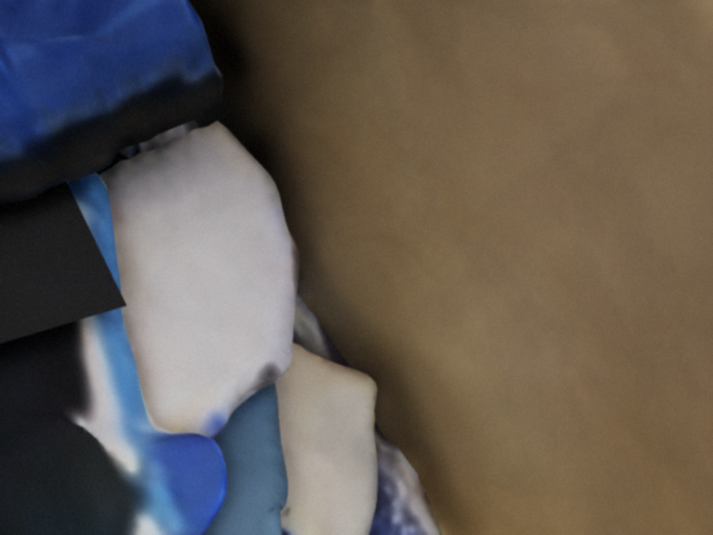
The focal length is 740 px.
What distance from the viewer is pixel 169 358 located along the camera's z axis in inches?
9.70

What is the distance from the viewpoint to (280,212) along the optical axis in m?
0.289

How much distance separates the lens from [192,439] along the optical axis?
23.2 centimetres

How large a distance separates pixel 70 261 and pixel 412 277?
0.132m

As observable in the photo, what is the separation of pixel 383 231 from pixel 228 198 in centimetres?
6.3

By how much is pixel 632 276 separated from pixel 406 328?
12.0 cm

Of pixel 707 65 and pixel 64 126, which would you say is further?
pixel 64 126

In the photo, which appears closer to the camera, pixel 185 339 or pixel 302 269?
pixel 185 339

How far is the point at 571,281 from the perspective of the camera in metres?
0.225

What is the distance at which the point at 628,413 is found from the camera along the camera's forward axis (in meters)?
0.223

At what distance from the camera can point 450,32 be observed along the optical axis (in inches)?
8.37

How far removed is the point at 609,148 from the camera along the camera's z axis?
18.8 centimetres

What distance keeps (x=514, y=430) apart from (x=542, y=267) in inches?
2.97

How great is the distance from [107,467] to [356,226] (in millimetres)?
139

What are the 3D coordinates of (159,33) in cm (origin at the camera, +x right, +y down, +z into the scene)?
(-5.8, -6.8, 21.7)

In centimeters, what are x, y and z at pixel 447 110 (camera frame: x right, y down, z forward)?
(2.9, -5.0, 23.6)

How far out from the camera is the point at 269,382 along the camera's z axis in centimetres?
26.0

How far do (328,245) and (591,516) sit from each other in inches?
5.83

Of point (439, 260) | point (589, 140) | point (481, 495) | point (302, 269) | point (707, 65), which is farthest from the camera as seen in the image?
point (302, 269)

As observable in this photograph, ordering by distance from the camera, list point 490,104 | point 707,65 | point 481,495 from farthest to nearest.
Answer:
point 481,495
point 490,104
point 707,65

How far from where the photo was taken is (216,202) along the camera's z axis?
27.9cm

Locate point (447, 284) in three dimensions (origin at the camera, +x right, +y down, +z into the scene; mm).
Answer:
(35, 7, 282)
